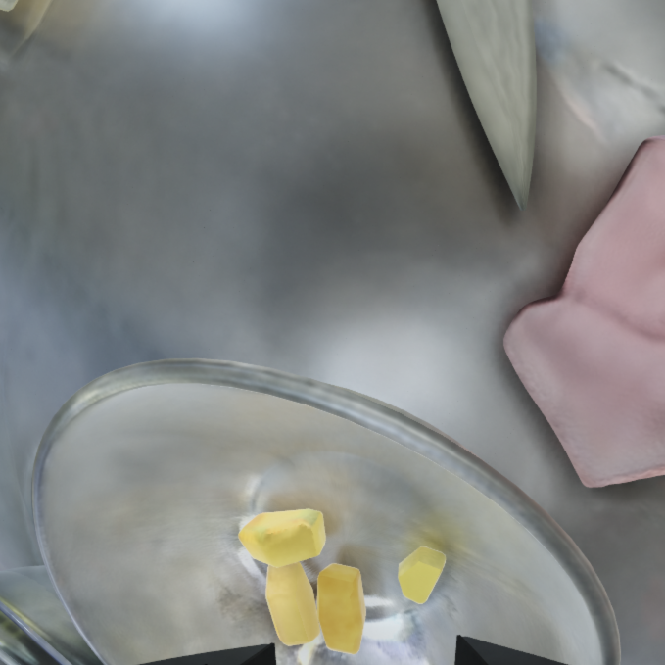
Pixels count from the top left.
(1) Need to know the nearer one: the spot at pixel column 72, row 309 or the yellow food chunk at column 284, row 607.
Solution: the yellow food chunk at column 284, row 607
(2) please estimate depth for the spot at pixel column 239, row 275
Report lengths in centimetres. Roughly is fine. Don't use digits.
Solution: fifteen centimetres
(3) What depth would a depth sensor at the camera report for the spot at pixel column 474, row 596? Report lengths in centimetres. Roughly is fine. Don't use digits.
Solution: fourteen centimetres
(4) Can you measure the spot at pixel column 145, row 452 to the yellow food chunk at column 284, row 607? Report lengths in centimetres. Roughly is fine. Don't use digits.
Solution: eight centimetres
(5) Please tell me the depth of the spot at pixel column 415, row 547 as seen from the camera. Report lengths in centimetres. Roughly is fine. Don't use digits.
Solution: fifteen centimetres
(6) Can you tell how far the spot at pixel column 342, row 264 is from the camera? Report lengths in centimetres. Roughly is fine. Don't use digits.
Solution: fourteen centimetres
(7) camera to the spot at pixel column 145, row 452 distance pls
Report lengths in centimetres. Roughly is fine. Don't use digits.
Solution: fourteen centimetres
